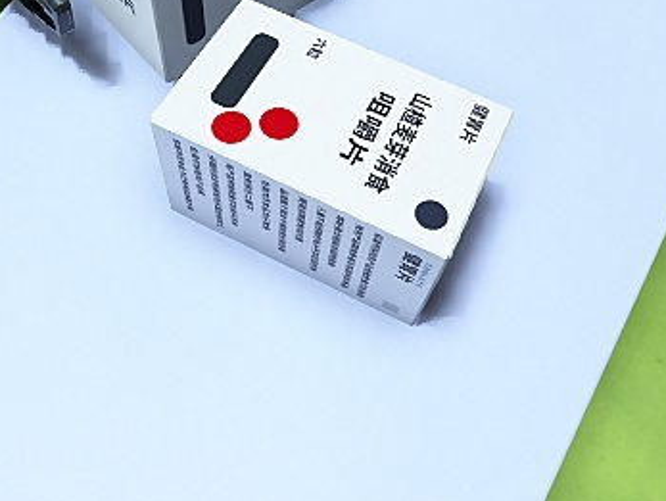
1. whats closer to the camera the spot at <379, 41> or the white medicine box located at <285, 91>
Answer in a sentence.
Of the spot at <379, 41> and the white medicine box located at <285, 91>, the camera is closer to the white medicine box located at <285, 91>.
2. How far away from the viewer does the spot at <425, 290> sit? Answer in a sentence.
In this image, the depth of the spot at <425, 290> is roughly 146 mm.
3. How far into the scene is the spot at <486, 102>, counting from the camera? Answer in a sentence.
From the look of it, the spot at <486, 102> is 148 mm from the camera.
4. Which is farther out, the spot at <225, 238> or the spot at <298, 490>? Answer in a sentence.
In terms of distance to the camera, between the spot at <225, 238> and the spot at <298, 490> the larger belongs to the spot at <225, 238>.
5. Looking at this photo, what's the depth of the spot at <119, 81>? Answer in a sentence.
Along the camera's viewing axis, the spot at <119, 81> is 189 mm out.
